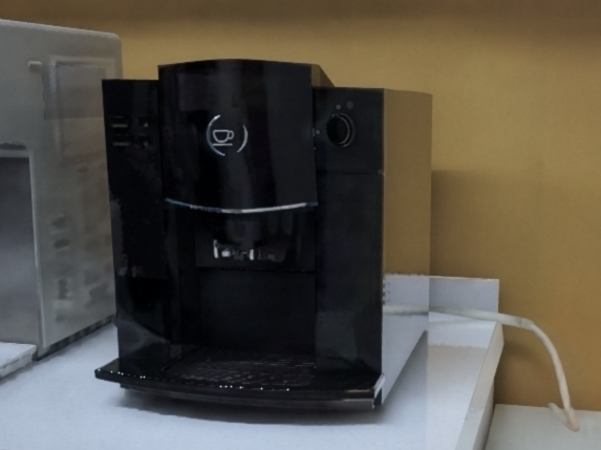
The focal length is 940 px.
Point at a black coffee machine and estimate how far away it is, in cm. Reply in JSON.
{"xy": [241, 245], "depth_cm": 90.2}
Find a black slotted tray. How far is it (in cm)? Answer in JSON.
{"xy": [198, 354], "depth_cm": 99.9}
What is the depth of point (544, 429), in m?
1.258
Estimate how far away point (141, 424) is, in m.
0.909
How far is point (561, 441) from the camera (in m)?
1.218
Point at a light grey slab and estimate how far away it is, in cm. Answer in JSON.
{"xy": [5, 370], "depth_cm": 104.5}
